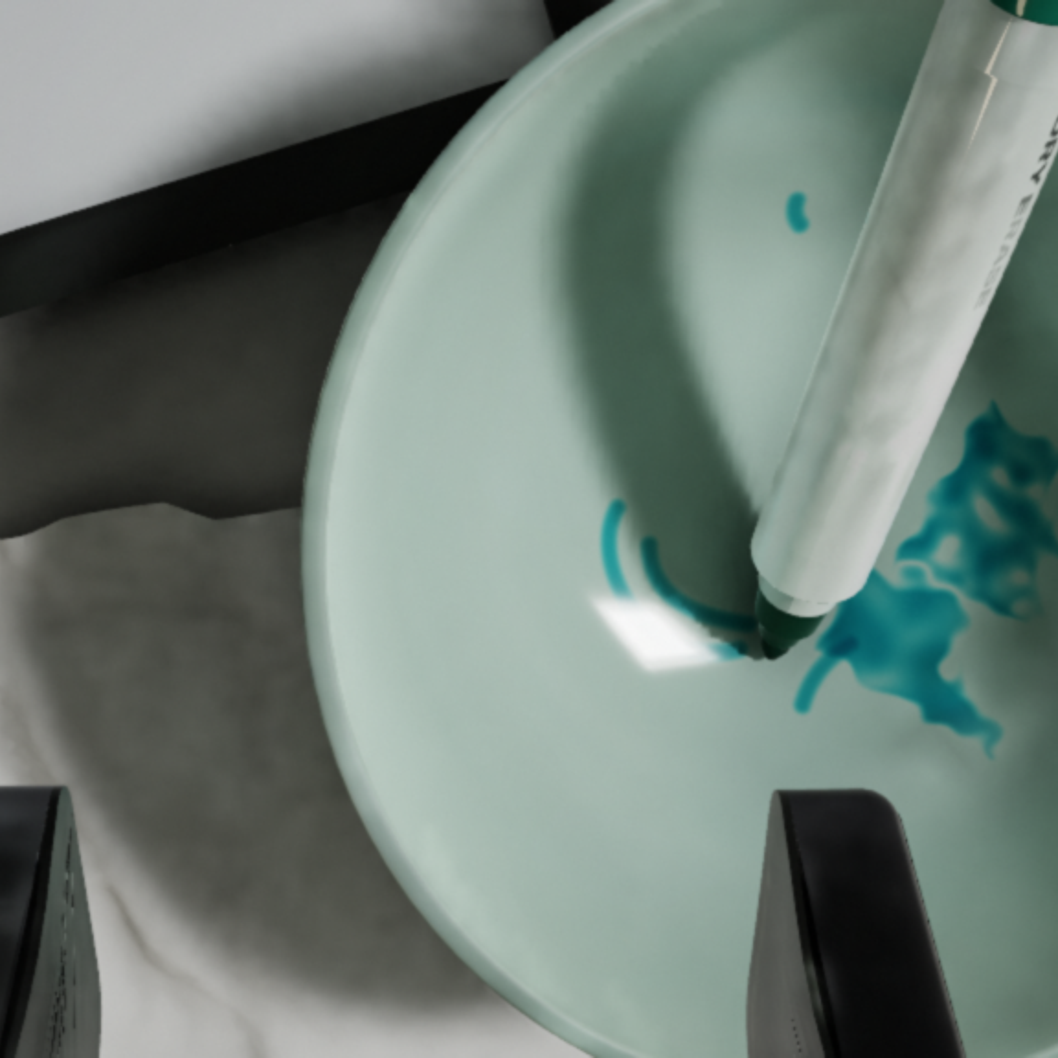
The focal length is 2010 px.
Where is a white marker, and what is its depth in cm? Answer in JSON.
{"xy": [932, 230], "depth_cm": 24.4}
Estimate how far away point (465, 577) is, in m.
0.299
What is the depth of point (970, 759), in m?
0.310
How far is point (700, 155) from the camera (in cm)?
29.2
